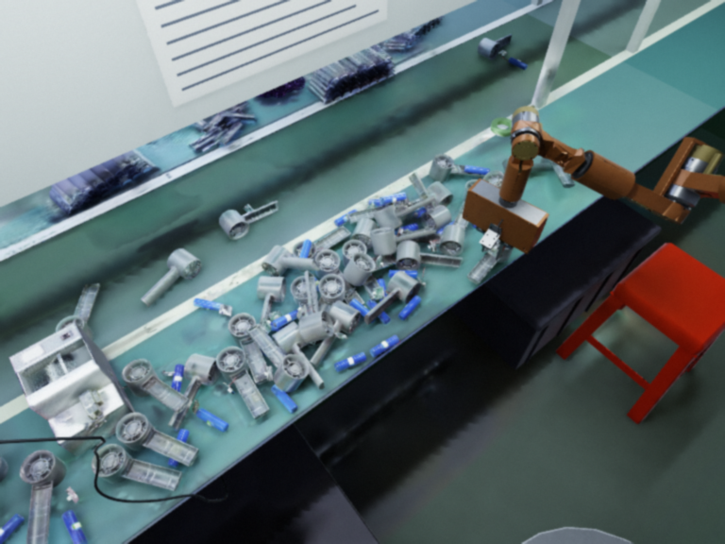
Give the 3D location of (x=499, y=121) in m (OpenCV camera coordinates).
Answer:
(0.390, -0.427, 1.441)

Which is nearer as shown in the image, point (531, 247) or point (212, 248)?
point (531, 247)

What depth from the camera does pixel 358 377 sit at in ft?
5.903

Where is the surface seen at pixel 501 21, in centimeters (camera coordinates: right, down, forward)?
(49.2, -88.5, 179.3)

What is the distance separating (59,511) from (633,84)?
5.937ft

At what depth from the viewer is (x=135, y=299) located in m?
1.102

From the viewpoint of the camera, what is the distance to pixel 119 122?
73.0cm

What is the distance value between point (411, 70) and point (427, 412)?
1125 mm

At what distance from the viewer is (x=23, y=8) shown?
22.61 inches

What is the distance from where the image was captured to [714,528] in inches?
59.38

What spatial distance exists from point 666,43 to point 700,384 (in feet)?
3.852

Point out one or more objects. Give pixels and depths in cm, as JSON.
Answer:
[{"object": "red stool", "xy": [697, 319], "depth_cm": 142.5}, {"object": "grey housing", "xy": [236, 365], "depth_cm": 95.8}, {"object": "silver machine", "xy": [82, 403], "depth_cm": 86.2}]

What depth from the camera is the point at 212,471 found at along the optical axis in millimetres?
886

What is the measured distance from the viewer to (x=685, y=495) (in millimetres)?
1563

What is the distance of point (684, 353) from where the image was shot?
1.434 m

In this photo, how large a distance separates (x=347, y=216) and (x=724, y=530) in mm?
1456

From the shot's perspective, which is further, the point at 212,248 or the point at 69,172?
the point at 212,248

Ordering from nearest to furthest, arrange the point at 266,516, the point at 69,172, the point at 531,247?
the point at 69,172
the point at 531,247
the point at 266,516
